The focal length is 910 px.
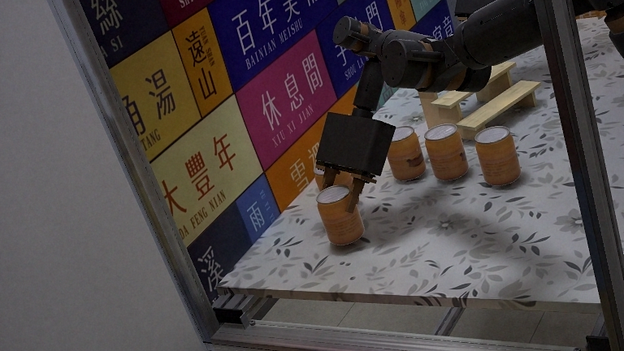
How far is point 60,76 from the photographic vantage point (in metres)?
2.271

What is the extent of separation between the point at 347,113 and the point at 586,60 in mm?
527

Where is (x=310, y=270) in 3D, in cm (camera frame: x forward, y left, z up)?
(154.5, 0.2, -16.2)

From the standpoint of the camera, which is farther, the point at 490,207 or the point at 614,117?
the point at 614,117

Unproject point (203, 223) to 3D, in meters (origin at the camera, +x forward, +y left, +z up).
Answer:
(1.588, 0.189, -0.084)

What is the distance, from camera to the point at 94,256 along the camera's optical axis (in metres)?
2.347

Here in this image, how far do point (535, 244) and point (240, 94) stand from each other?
2.000 ft

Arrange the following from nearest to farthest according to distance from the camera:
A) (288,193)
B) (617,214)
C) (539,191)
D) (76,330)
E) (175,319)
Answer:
(617,214), (539,191), (288,193), (76,330), (175,319)

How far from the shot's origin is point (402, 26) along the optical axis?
2.196 meters

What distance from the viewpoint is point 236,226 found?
166.2 cm

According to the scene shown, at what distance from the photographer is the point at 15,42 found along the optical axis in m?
2.162

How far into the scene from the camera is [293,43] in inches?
71.77

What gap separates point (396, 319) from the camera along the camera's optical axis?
2.659 m

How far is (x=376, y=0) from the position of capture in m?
2.103

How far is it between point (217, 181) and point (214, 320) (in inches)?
9.69

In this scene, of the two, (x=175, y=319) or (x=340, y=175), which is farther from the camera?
(x=175, y=319)

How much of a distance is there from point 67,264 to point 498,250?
1247mm
